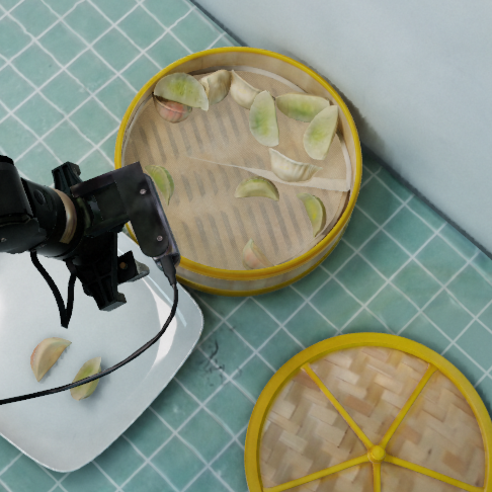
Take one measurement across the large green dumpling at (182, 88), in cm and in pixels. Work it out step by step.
Physical size ≈ 5.3 cm
Edge pixels: (159, 80), (206, 96)
Size in the image = √((206 - 159)² + (96 - 80)²) = 50 px
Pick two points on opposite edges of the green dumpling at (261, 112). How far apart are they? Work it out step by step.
Physical size ≈ 5.6 cm
Edge pixels: (259, 93), (266, 145)
Size in the image = √((266 - 259)² + (145 - 93)²) = 52 px
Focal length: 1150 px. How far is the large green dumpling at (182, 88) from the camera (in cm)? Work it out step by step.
Depth = focal length × physical size / size in the image = 1150 × 5.3 / 50 = 121.9 cm
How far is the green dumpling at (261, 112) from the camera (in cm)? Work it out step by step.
Depth = focal length × physical size / size in the image = 1150 × 5.6 / 52 = 123.8 cm
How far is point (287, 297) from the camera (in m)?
1.22
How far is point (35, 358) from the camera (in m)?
1.16
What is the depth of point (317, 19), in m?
1.15
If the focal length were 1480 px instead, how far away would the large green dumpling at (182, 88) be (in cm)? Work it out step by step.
Depth = focal length × physical size / size in the image = 1480 × 5.3 / 50 = 156.9 cm
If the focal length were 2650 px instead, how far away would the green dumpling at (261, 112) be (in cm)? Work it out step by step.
Depth = focal length × physical size / size in the image = 2650 × 5.6 / 52 = 285.4 cm
